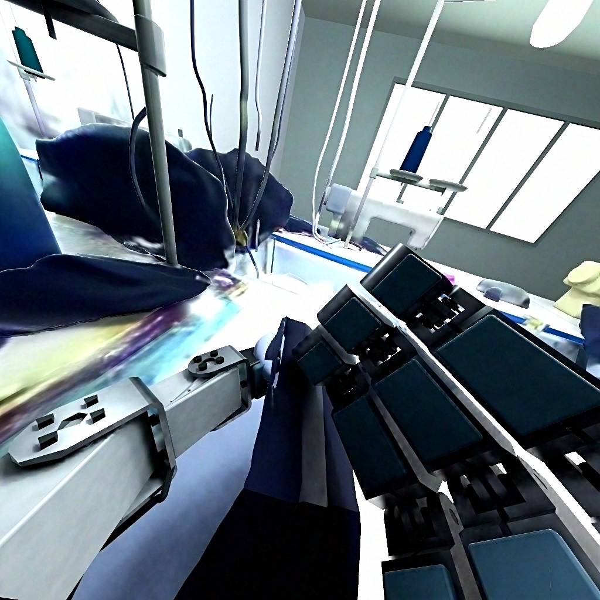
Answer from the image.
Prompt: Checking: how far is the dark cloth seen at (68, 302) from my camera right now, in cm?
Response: Roughly 21.0 centimeters

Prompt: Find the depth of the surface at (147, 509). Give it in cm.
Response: Roughly 7.2 centimeters

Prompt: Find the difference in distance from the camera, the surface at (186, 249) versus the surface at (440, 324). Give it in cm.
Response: Roughly 27.9 centimeters

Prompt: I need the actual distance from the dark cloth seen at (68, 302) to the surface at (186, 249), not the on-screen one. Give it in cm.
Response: Roughly 18.6 centimeters

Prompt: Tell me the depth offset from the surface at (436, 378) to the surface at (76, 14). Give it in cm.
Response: Roughly 12.6 centimeters

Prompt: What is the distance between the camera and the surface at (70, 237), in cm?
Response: Roughly 35.4 centimeters

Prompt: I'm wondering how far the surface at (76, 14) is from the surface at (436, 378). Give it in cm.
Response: Roughly 46.2 centimeters

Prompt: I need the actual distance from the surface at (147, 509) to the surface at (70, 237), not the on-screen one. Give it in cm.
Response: Roughly 50.9 centimeters

